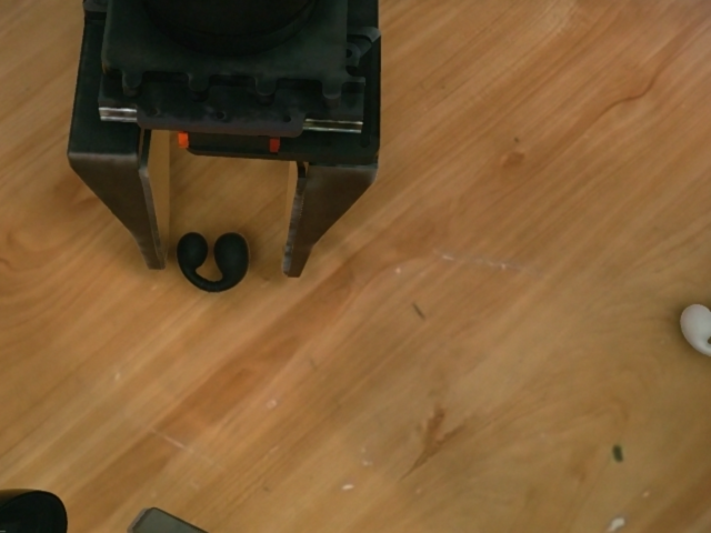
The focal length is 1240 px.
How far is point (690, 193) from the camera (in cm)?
47.8
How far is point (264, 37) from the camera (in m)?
0.368
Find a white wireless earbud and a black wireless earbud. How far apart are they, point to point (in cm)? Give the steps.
White wireless earbud: at (698, 324), depth ≈ 45.1 cm
Black wireless earbud: at (231, 264), depth ≈ 44.8 cm
Offset across the image ≈ 17.1 cm
Depth offset = 45.1 - 44.8 = 0.3 cm
Distance = √(offset across the image² + depth offset²) = √(17.1² + 0.3²) = 17.1 cm
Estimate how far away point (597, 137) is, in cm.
48.3
